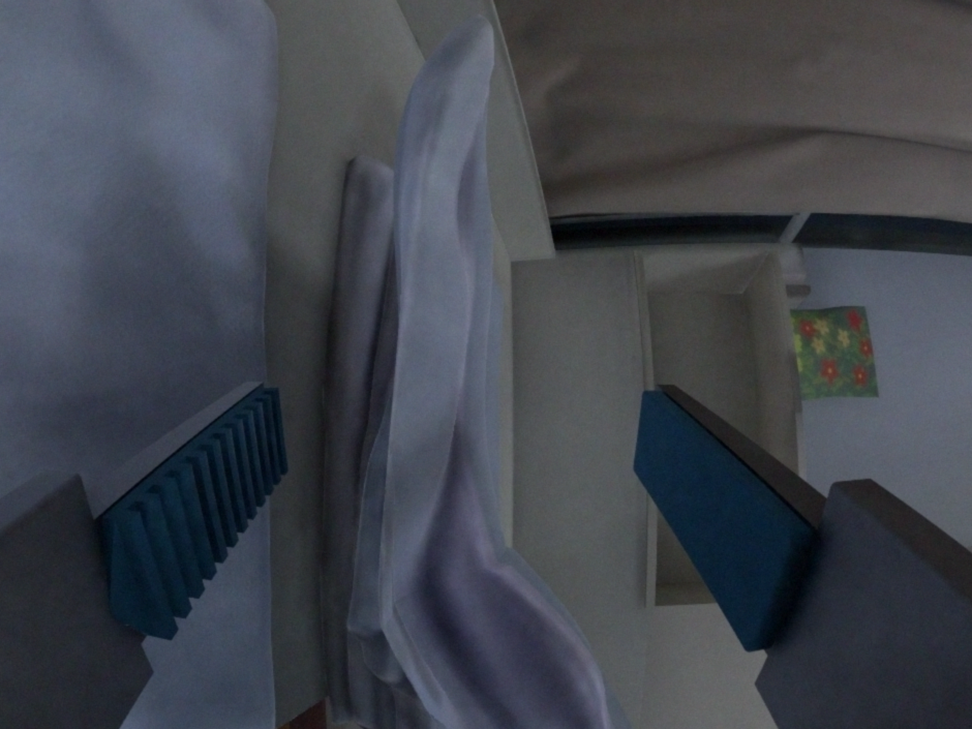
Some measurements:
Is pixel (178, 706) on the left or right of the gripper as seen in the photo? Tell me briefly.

Easy: left.

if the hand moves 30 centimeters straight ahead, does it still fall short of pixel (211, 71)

No.

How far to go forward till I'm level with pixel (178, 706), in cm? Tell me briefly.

Pixel (178, 706): 1.0 centimeters.

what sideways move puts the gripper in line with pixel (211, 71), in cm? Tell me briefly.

Looks like 10.8 centimeters left.

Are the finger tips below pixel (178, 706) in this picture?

No.

